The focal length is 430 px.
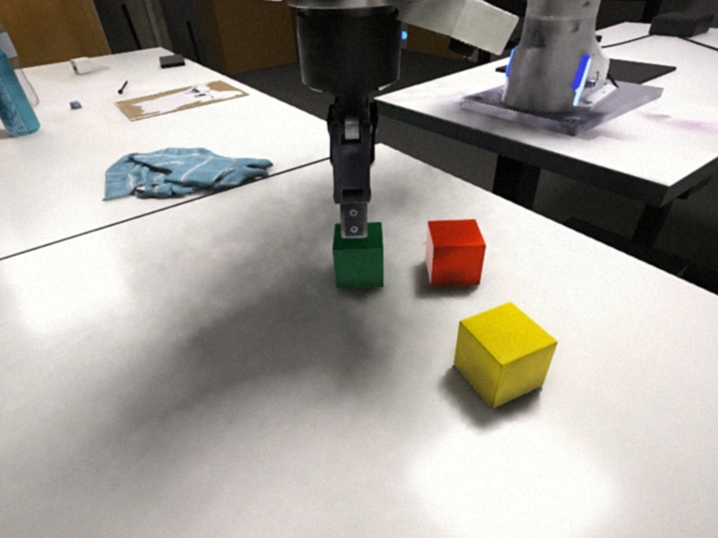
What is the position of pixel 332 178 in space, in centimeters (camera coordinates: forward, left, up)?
(65.3, 4.3, 13.9)

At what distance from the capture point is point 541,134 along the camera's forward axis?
72.2 cm

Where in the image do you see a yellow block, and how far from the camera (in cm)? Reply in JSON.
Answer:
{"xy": [489, 348], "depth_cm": 30.2}

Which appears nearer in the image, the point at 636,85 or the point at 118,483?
the point at 118,483

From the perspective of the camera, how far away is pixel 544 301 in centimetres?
41.2

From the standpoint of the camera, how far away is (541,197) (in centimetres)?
208.9

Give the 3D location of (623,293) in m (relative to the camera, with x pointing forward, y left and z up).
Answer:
(0.416, -0.253, -0.024)

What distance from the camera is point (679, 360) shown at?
350mm

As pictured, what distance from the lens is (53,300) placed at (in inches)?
17.46

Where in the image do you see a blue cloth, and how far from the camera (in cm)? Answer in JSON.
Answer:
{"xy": [202, 173], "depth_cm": 64.0}

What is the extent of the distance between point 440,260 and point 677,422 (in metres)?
0.216

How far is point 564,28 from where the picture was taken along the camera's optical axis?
692 millimetres

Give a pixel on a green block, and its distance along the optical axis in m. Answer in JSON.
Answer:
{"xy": [359, 259], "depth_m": 0.417}

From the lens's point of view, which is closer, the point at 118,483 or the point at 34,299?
the point at 118,483

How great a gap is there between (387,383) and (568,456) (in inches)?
5.24

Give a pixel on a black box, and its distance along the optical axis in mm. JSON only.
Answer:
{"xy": [696, 24], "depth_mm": 1244}

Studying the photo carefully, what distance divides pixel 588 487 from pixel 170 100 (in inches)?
45.47

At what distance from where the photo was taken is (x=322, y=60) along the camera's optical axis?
292 millimetres

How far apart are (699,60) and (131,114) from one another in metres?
1.363

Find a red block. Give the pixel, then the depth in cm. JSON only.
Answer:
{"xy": [453, 265], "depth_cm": 41.9}

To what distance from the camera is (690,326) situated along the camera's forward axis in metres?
0.378

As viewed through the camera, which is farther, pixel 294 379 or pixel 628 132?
pixel 628 132
